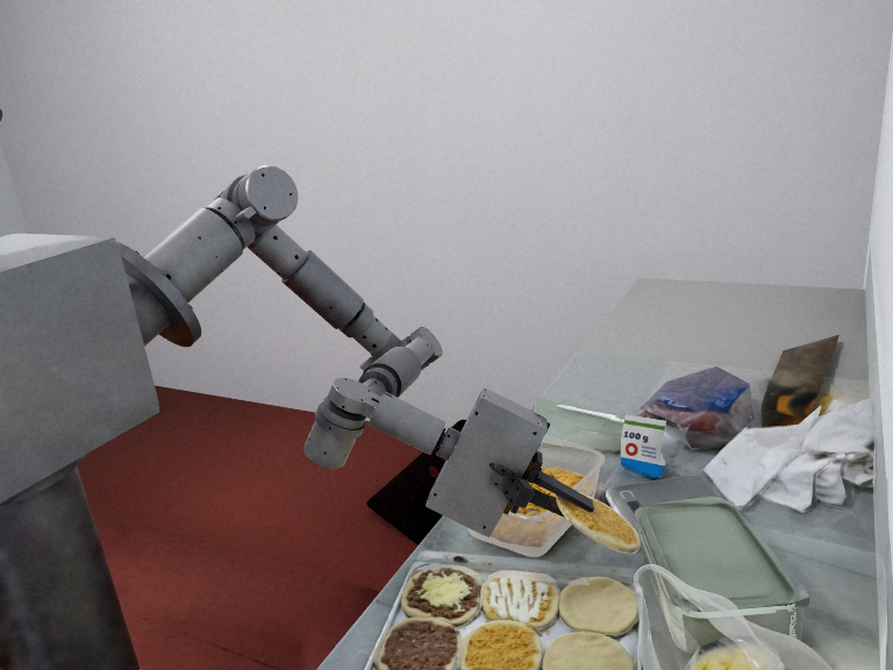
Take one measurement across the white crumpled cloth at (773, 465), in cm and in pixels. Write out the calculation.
Actual size ≈ 25.9 cm
Opposite edges: (710, 477), (874, 447)
Size in pixels = √((874 − 710)² + (477 − 447)²) = 167 px
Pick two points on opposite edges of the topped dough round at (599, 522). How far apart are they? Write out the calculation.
Actual size ≈ 9.6 cm
Opposite edges: (566, 500), (639, 549)
Size in pixels = √((639 − 566)² + (549 − 500)²) = 88 px
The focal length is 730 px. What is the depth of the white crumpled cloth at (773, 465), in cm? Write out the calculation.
Distance from the camera = focal length × actual size / size in pixels = 730 × 25.9 / 167 = 113.2 cm
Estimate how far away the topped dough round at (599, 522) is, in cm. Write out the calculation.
Distance from the camera = focal length × actual size / size in pixels = 730 × 9.6 / 88 = 79.6 cm
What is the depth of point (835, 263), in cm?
232.2
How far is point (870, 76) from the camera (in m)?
2.106
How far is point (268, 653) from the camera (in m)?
2.149
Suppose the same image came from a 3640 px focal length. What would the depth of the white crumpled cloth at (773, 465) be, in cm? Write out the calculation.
Distance from the camera = focal length × actual size / size in pixels = 3640 × 25.9 / 167 = 564.5 cm
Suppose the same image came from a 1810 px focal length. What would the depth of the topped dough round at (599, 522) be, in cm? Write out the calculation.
Distance from the camera = focal length × actual size / size in pixels = 1810 × 9.6 / 88 = 197.5 cm
